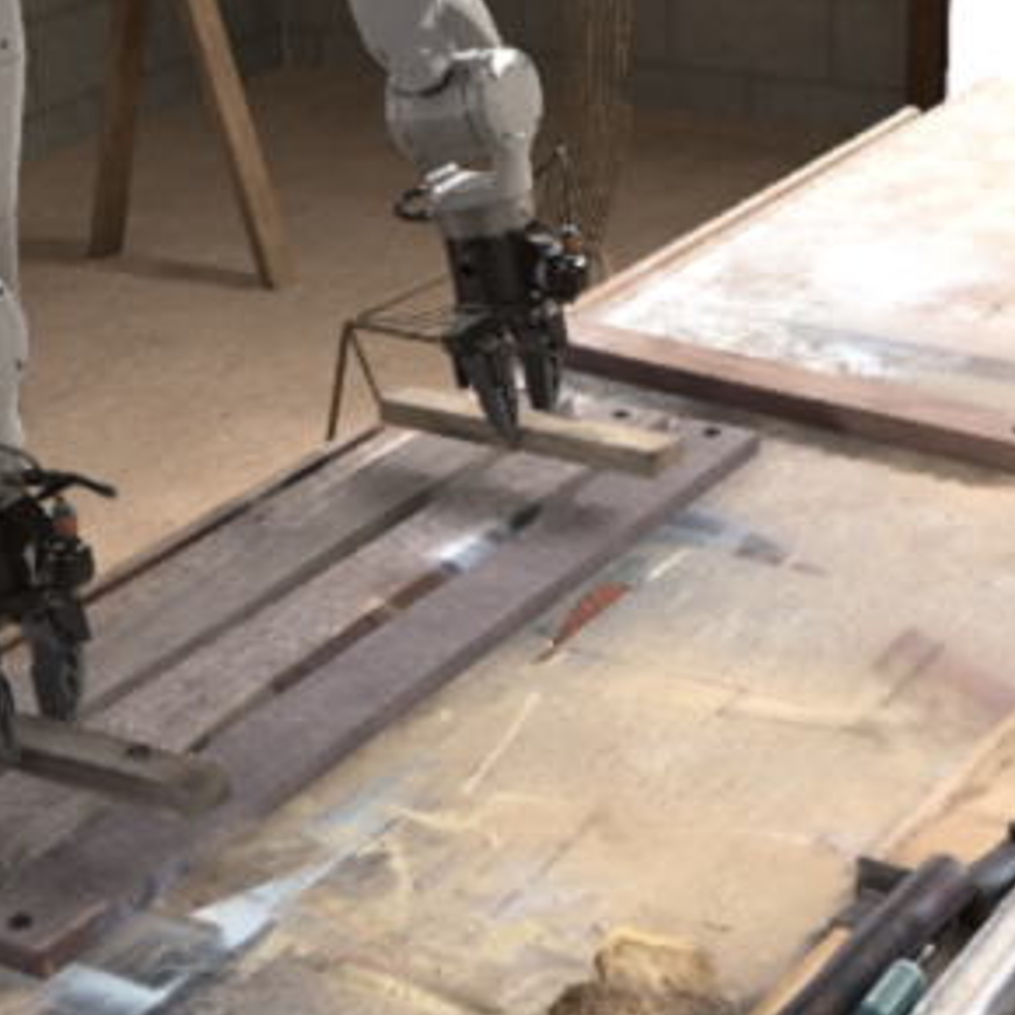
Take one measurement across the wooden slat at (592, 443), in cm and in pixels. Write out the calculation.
Actual span ≈ 13.3 cm
Opposite edges: (518, 430), (685, 461)
Span in the image = √((685 - 518)² + (461 - 430)²) = 170 px
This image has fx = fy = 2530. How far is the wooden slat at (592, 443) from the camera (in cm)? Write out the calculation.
Depth = focal length · actual span / span in the image = 2530 · 13.3 / 170 = 197.9 cm
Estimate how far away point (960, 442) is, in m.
2.03
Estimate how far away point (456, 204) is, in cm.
188.5
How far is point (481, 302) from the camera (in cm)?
191.4
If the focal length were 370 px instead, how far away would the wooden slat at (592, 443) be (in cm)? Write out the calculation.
Depth = focal length · actual span / span in the image = 370 · 13.3 / 170 = 28.9 cm
